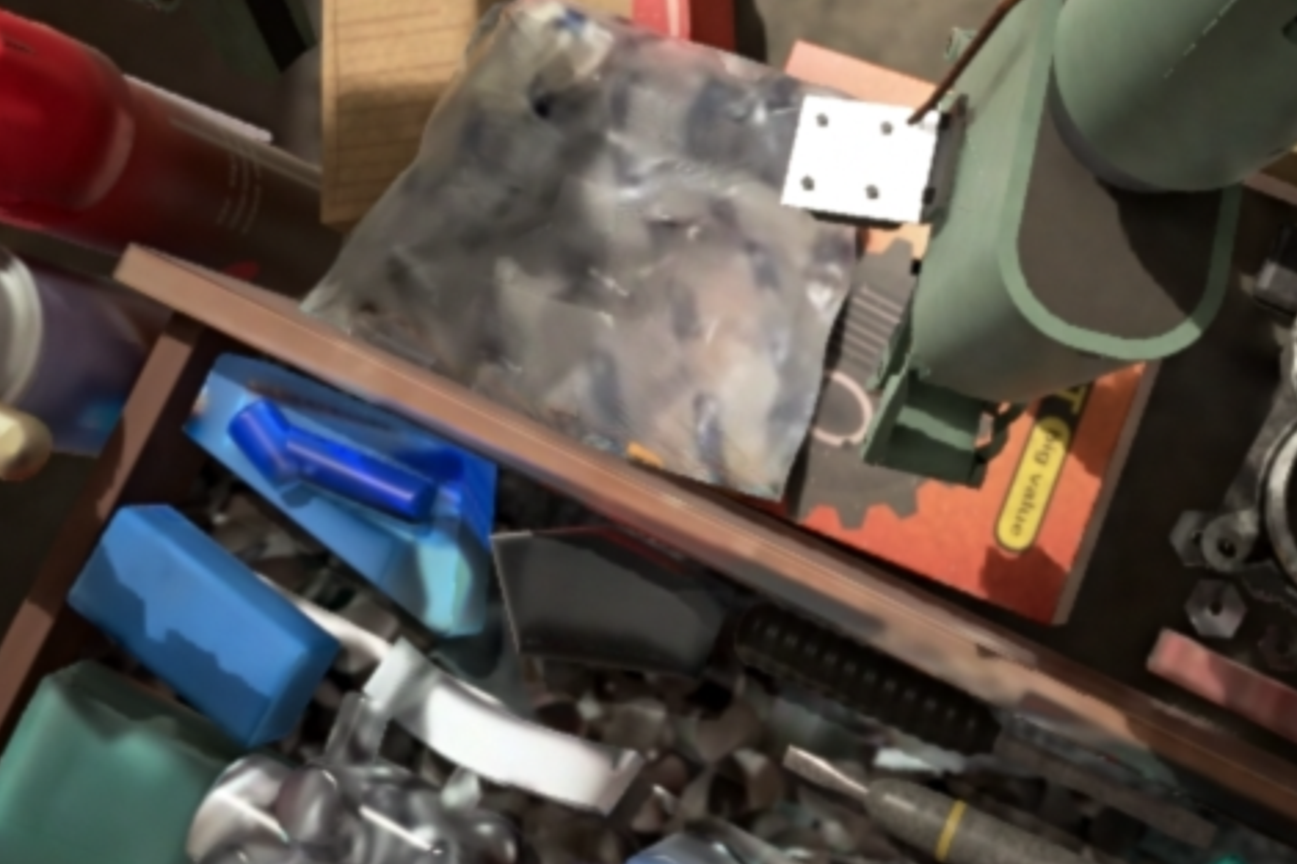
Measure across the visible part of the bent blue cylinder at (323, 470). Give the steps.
Actual size ≈ 7.8 cm
Edges: (226, 422), (424, 520)
Size in the image = sqrt((424 - 226)^2 + (520 - 422)^2) = 221 px
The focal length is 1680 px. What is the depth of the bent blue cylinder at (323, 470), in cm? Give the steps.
Depth = focal length * actual size / size in the image = 1680 * 7.8 / 221 = 59.3 cm
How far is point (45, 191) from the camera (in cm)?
56.5
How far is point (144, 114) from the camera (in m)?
0.602
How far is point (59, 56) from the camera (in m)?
0.565
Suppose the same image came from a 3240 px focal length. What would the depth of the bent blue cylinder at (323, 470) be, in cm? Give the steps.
Depth = focal length * actual size / size in the image = 3240 * 7.8 / 221 = 114.4 cm
